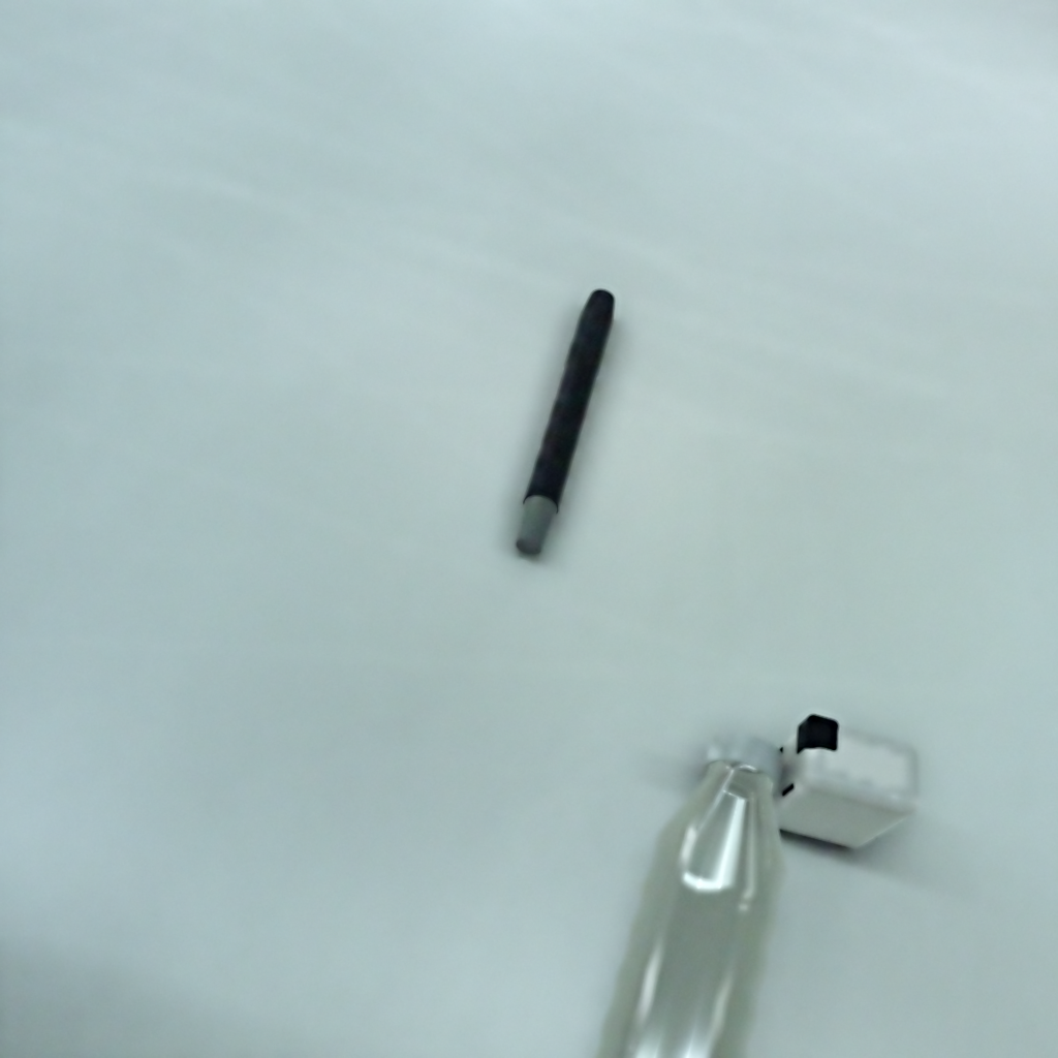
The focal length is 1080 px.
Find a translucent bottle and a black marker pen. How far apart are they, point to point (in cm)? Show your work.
Translucent bottle: at (689, 921), depth ≈ 27.9 cm
Black marker pen: at (564, 416), depth ≈ 38.8 cm
Gap across the image ≈ 14.5 cm
Depth gap = 38.8 − 27.9 = 10.9 cm
Total distance = √(gap across the image² + depth gap²) = √(14.5² + 10.9²) = 18.1 cm
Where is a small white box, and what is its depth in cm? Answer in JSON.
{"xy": [841, 792], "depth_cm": 30.4}
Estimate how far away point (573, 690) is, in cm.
34.9
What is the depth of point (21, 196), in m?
0.412
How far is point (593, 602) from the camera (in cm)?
36.7
